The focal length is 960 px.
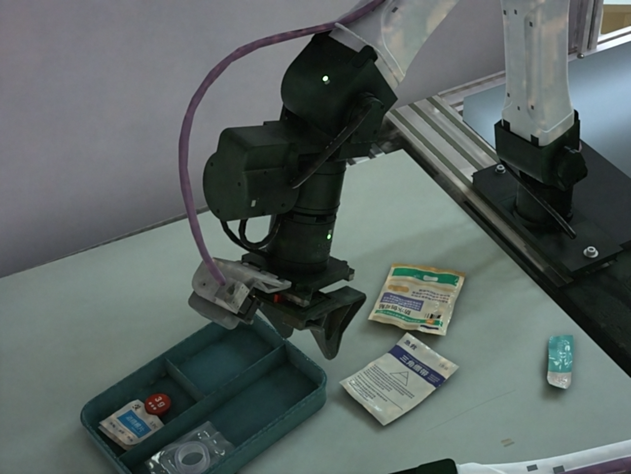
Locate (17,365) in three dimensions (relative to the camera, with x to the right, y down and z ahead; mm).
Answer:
(-325, 140, 1046)

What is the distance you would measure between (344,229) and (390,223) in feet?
0.188

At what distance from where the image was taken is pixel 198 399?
3.206ft

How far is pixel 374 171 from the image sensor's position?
1.253 metres

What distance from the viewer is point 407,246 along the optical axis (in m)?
1.139

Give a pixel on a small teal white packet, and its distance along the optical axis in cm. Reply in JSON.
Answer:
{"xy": [556, 360], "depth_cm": 98.0}

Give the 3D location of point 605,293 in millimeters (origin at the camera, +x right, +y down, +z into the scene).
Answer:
(317, 61, 1049)

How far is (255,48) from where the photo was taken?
0.789 metres

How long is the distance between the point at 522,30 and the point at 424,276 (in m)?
0.305

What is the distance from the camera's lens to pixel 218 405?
97.4cm

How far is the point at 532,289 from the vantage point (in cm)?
107.1

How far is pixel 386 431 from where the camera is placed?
3.090 ft

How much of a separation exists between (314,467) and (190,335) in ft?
0.656

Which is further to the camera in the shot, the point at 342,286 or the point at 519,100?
the point at 342,286

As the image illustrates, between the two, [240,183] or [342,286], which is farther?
[342,286]

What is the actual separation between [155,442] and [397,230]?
1.315 feet

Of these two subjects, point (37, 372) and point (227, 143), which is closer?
point (227, 143)

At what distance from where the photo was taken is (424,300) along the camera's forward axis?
1.057m
